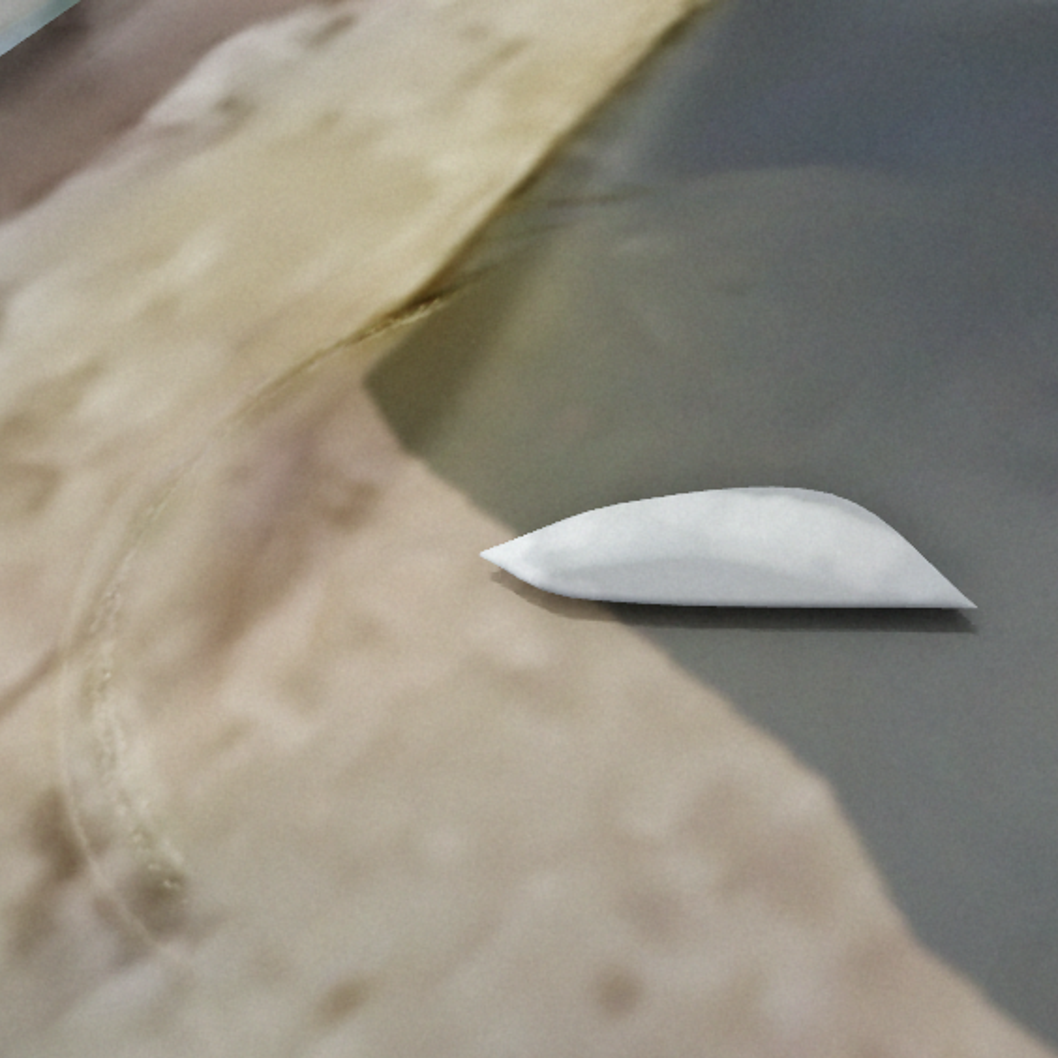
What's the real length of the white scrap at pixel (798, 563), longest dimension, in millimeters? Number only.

43

